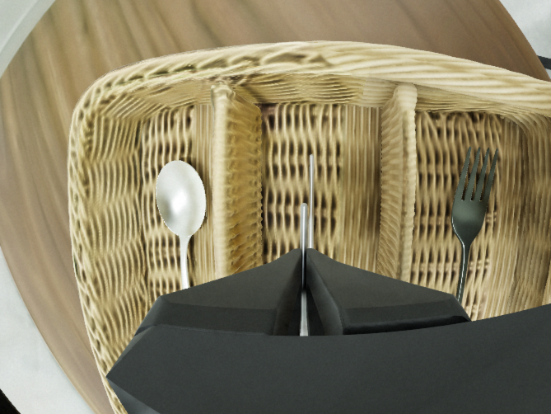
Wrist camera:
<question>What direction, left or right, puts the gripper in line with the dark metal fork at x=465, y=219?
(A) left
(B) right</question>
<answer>(B)</answer>
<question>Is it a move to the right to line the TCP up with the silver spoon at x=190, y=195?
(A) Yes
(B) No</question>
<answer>(B)</answer>
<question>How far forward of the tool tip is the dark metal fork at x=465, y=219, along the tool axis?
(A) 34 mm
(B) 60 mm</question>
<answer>(B)</answer>
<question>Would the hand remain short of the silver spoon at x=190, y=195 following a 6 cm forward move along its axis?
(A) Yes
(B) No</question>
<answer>(A)</answer>
